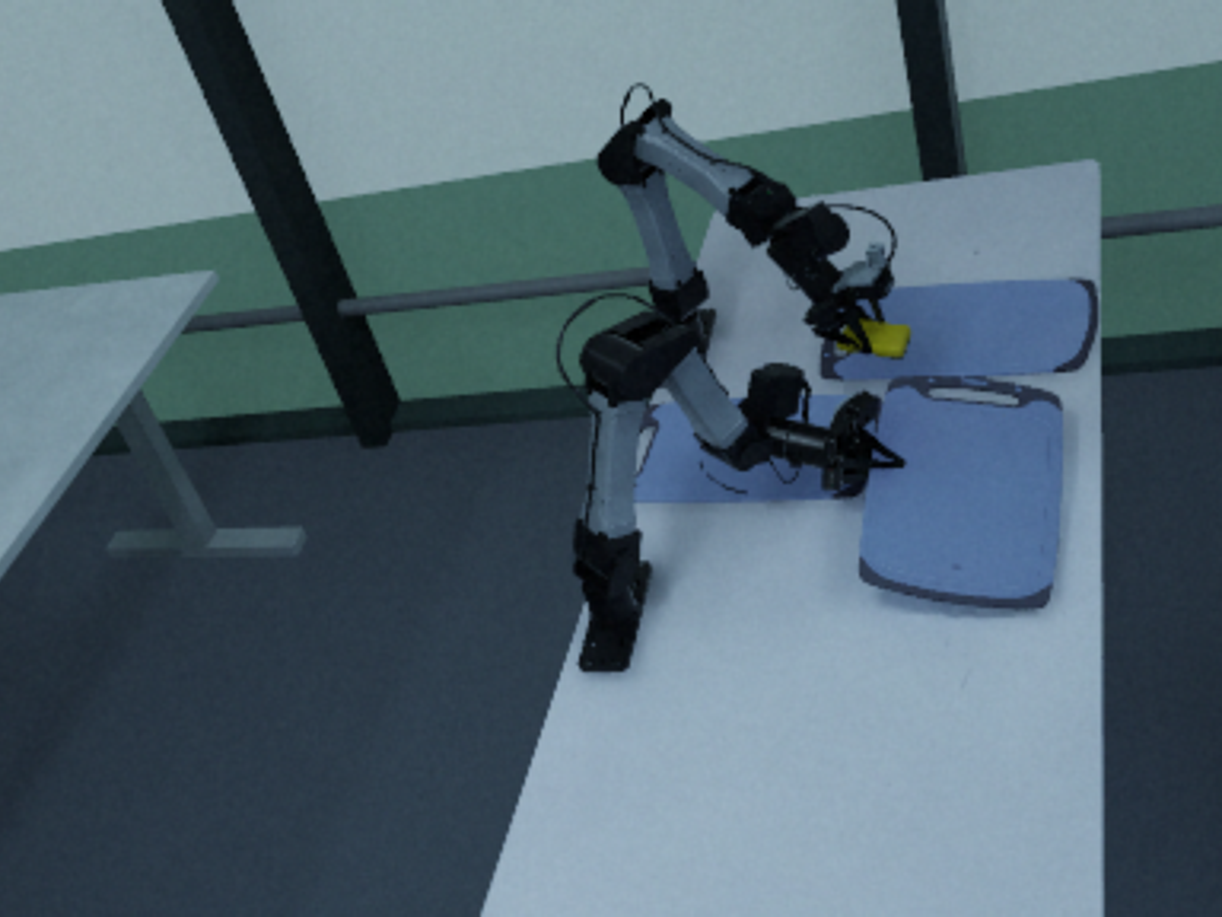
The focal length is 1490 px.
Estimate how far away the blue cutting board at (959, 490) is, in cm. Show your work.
True size ≈ 23.7 cm
Edges: (868, 480), (1059, 501)
Size in the image = √((1059 - 868)² + (501 - 480)²) = 192 px
Distance from the camera = focal length · true size / size in the image = 1490 · 23.7 / 192 = 183.9 cm
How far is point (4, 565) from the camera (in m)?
2.69
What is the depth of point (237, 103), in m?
3.36
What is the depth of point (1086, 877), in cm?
153.6
